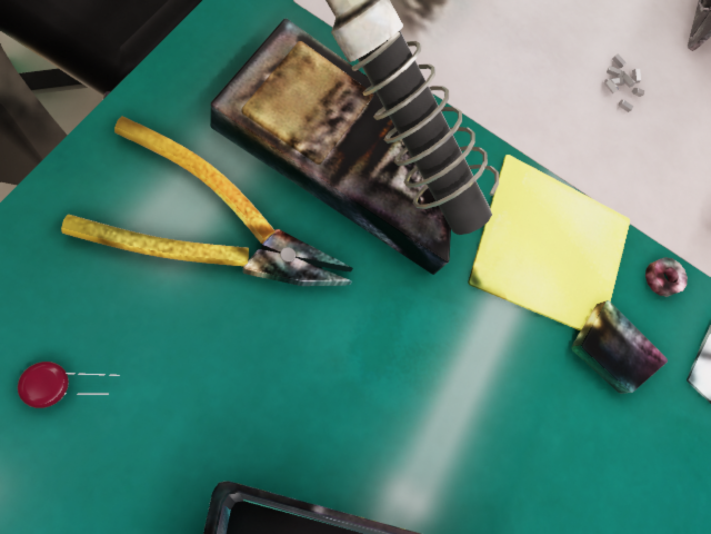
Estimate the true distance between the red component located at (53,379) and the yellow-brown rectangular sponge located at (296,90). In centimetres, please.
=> 18.1 centimetres.
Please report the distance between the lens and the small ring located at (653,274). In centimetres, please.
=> 34.1 centimetres.
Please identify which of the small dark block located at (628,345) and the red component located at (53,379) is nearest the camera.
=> The red component.
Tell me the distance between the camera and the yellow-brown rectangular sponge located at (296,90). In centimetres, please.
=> 30.1 centimetres.
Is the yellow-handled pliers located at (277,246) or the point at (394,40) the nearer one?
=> The point at (394,40).
